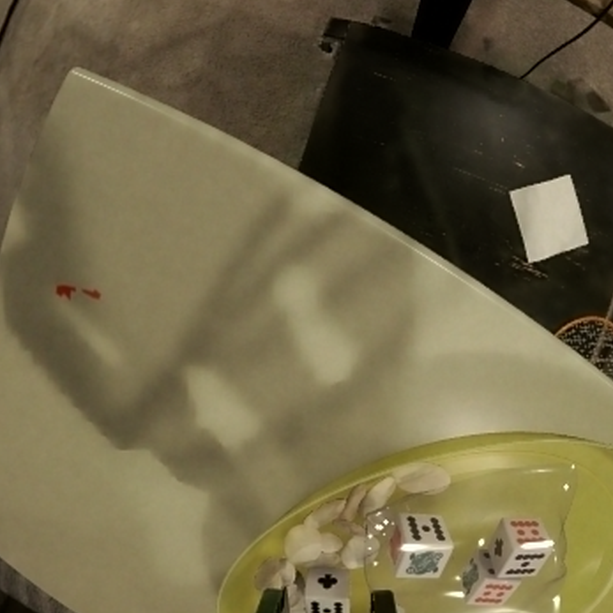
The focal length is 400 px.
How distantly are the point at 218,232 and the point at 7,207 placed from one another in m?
1.789

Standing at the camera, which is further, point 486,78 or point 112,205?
point 486,78

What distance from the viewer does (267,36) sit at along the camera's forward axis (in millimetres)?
1103

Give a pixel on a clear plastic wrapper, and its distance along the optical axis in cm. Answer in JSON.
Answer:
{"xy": [470, 578], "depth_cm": 9.9}

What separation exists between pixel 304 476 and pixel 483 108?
0.866 metres

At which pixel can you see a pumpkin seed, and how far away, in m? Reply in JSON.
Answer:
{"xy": [301, 539], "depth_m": 0.117}

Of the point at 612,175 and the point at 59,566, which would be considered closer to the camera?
the point at 59,566

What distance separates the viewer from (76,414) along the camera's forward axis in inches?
4.98

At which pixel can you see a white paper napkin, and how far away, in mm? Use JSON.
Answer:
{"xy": [537, 221], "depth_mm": 762}

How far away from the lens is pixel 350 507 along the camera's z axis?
4.47 inches

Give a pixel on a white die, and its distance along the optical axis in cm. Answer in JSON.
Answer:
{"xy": [327, 605], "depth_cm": 10.9}

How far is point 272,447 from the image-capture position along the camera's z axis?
11.9 centimetres

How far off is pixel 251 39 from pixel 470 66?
75.0 centimetres

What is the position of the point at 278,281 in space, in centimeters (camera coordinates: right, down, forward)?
(-0.8, -0.7, 10.8)

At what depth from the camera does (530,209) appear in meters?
0.759

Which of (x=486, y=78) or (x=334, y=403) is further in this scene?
(x=486, y=78)

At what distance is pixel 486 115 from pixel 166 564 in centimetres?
90.7

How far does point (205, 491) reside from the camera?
0.412ft

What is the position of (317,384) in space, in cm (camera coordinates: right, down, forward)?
(0.3, 2.2, 11.3)

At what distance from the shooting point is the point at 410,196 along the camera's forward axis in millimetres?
794

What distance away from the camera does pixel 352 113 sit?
775 millimetres
